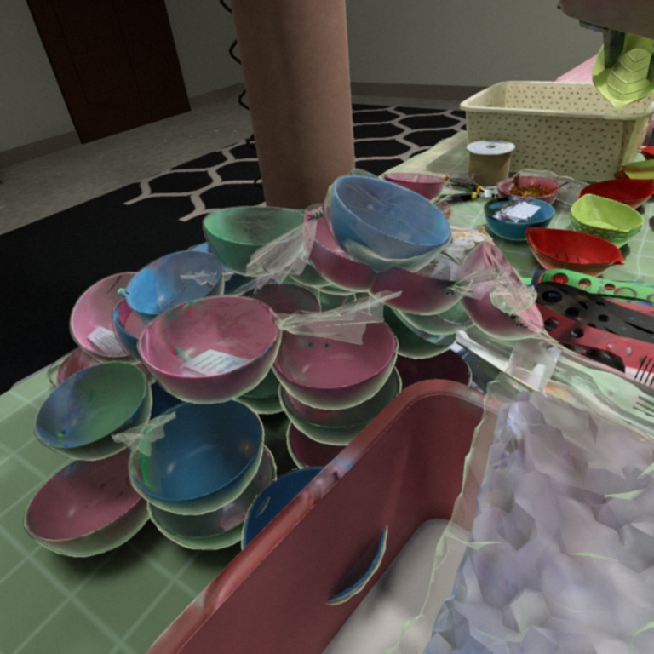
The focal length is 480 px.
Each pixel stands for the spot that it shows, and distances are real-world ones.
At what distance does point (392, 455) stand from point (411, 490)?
38 millimetres

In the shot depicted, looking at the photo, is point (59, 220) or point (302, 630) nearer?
point (302, 630)

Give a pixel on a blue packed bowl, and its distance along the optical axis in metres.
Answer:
(378, 209), 0.303 metres

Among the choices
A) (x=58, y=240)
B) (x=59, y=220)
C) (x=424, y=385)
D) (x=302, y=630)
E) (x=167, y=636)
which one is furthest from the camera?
(x=59, y=220)

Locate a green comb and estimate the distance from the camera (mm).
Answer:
[576, 278], 484 mm

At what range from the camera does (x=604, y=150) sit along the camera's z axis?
70.4 centimetres

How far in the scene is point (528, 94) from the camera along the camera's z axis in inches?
34.88

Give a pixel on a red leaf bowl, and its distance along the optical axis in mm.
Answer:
(559,240), 566 mm

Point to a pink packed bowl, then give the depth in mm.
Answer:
(188,341), 284 mm

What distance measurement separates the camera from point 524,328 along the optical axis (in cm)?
30.8

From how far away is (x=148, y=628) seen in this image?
281 mm

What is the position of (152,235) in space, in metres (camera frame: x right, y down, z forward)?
(-0.604, -0.318, 1.681)

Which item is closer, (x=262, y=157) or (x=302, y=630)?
(x=302, y=630)

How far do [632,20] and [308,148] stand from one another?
0.486 meters

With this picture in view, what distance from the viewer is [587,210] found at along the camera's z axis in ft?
2.025

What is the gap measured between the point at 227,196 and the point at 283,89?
1228 millimetres

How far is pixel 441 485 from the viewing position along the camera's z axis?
303 millimetres

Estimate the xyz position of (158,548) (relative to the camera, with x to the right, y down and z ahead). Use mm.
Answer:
(-111, 147, 321)

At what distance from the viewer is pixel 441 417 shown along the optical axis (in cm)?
28.6

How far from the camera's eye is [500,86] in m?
0.890

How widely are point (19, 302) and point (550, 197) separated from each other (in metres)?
1.396
